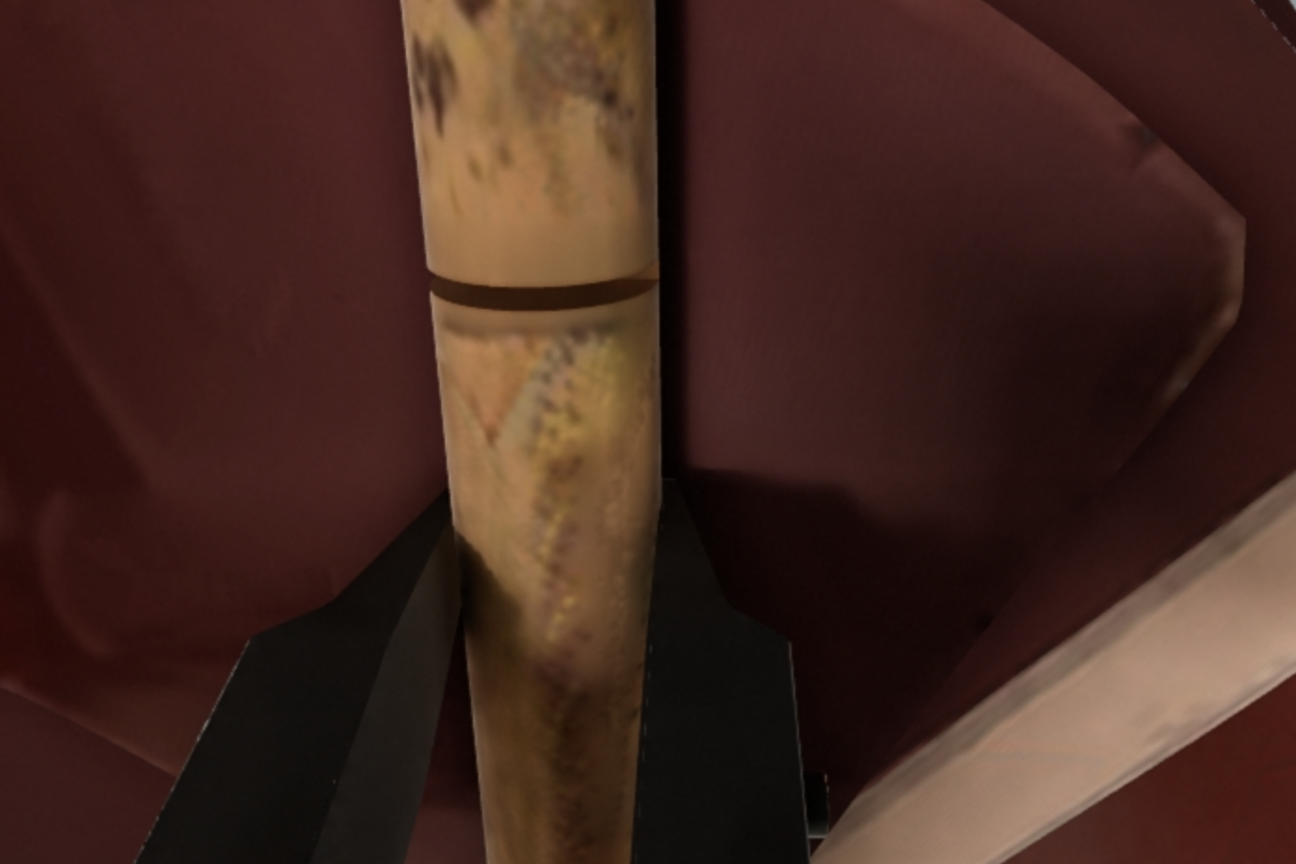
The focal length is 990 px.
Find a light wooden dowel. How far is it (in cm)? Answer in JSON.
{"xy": [509, 226], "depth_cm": 8.8}
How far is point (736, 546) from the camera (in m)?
0.126
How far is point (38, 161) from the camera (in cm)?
10.8
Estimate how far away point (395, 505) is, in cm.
12.4
